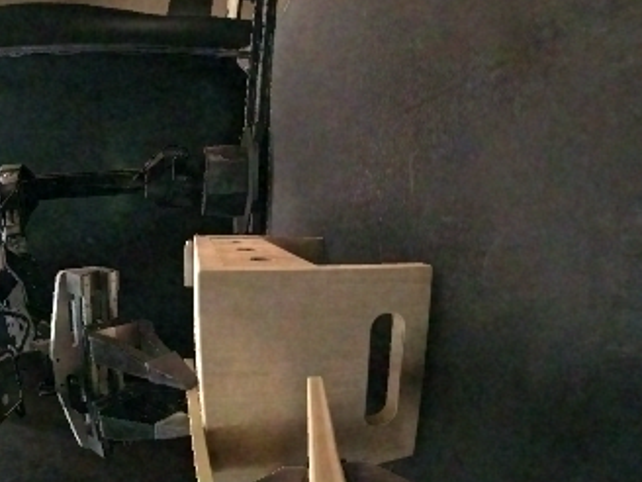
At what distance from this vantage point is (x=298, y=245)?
15.47 inches

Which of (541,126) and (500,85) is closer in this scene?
(541,126)

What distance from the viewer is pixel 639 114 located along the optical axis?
0.331 ft

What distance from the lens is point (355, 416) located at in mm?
213

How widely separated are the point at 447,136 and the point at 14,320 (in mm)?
394

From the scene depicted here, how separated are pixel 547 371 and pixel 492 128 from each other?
113mm

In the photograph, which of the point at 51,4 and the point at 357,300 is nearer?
the point at 357,300

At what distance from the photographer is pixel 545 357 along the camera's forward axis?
143 mm

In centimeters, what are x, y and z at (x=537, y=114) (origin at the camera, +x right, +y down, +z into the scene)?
(9.1, -5.3, 14.7)

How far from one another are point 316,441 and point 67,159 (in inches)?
35.95

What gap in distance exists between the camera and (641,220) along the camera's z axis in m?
0.103

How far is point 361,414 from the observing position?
21.4 cm

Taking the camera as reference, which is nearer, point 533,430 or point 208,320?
point 533,430

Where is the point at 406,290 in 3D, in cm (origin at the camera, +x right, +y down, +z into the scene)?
(4.6, 2.7, 21.6)

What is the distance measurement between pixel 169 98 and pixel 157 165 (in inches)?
10.14

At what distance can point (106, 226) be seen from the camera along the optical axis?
810 mm

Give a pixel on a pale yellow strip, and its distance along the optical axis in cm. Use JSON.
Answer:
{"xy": [198, 430], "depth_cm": 18.3}

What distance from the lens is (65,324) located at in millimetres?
254
